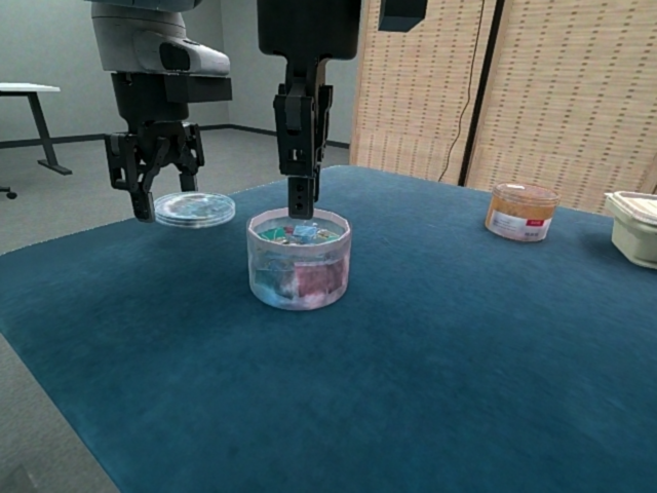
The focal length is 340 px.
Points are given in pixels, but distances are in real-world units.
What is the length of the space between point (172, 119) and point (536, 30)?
40.81 inches

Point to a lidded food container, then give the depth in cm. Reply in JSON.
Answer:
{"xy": [638, 234], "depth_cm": 40.3}

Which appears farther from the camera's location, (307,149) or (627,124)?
(627,124)

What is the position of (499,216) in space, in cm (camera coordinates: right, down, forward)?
(23.8, -4.2, 47.1)

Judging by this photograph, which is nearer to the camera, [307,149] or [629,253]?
[307,149]

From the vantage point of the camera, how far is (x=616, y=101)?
88.8cm

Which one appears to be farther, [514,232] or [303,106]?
[514,232]

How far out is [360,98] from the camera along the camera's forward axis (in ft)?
4.221

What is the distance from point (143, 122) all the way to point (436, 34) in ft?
3.419

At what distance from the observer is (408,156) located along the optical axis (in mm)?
1260

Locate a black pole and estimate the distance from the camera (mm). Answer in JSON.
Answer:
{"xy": [498, 14], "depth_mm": 752}

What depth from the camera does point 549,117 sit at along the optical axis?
0.982 meters

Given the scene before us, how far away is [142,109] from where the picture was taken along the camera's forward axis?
0.364 m

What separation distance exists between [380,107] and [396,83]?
0.097 meters

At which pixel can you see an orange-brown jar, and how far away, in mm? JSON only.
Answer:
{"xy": [535, 224], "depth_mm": 451}

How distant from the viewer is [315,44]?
22.5 cm

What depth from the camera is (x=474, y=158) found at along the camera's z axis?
1.129 meters

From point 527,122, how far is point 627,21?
29.4 centimetres

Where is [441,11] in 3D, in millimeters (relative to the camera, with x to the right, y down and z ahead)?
(351, -727, 1049)

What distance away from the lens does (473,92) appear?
3.521 feet
